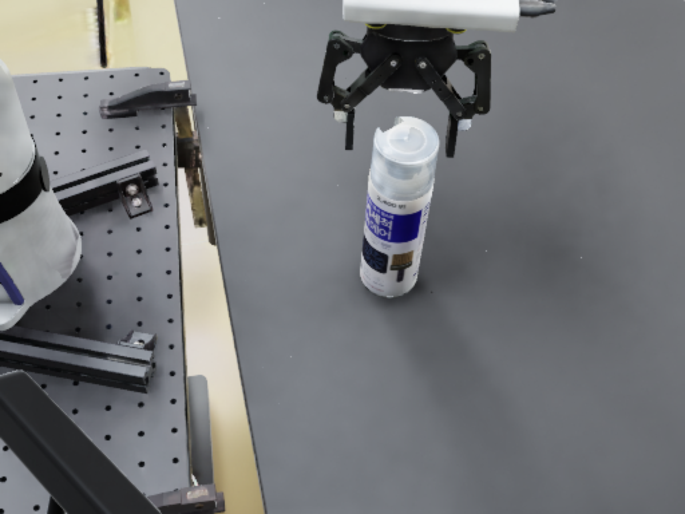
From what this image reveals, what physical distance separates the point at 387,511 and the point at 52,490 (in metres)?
0.362

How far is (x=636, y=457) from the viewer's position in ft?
2.943

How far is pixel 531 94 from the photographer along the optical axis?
118.2 cm

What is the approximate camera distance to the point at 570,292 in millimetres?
1006

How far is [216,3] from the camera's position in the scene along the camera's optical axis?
126.1 cm

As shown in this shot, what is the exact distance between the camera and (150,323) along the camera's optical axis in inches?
36.98

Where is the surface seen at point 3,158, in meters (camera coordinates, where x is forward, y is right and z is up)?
(0.767, -0.274, 0.079)

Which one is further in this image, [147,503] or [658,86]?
[658,86]

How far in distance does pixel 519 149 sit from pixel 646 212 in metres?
0.163

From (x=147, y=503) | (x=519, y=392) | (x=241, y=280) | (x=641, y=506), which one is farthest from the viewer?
(x=241, y=280)

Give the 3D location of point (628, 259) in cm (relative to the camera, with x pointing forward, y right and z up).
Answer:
(103.6, 31.2, -0.2)

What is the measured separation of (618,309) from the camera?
99.6 cm

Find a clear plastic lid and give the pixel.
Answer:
[395, 150]

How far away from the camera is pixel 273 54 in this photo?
47.51 inches

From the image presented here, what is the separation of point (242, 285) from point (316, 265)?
0.082 meters

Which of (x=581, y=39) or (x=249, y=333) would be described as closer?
(x=249, y=333)

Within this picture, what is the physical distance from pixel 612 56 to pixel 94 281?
2.347 feet

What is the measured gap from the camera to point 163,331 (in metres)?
0.934
